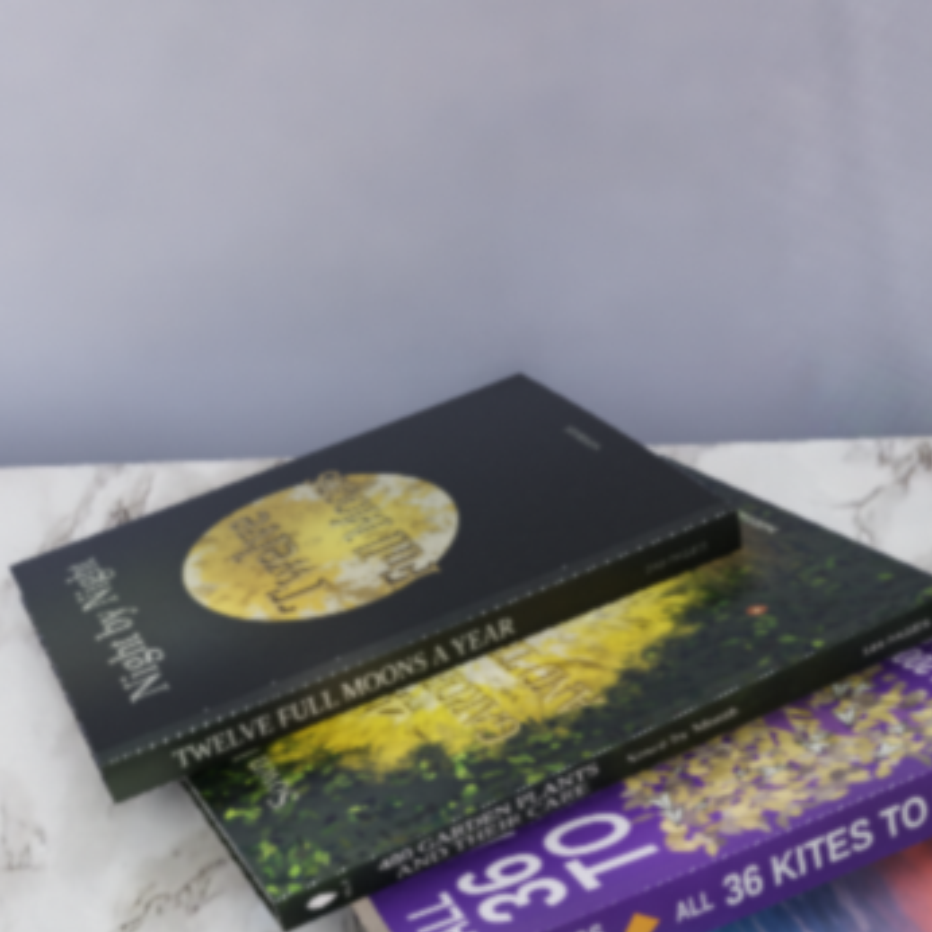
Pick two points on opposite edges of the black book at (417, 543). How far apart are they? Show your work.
Actual size ≈ 21.6 cm
Endpoints: (59, 686), (651, 450)
Size in pixels = √((651 - 59)² + (686 - 450)²) = 637 px
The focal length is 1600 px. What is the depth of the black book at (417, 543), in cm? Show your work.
Depth = focal length × actual size / size in pixels = 1600 × 21.6 / 637 = 54.3 cm
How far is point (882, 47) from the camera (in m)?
0.54
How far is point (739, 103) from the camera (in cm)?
56.3
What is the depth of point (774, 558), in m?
0.50
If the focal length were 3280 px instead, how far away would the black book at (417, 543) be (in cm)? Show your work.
Depth = focal length × actual size / size in pixels = 3280 × 21.6 / 637 = 111.2 cm
